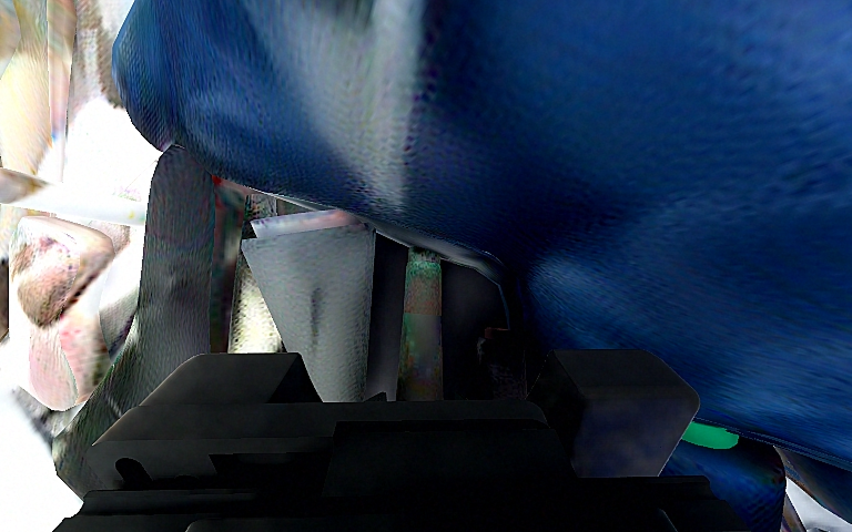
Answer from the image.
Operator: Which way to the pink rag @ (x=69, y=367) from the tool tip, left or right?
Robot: Left, no doubt.
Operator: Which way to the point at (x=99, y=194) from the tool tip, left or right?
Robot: Left, no doubt.
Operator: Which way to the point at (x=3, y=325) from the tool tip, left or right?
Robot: Left, no doubt.
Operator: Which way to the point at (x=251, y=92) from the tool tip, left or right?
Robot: Left, no doubt.
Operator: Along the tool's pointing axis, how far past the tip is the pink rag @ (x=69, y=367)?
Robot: 2.7 cm from the fingertips.
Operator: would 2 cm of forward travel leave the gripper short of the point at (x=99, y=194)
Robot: yep
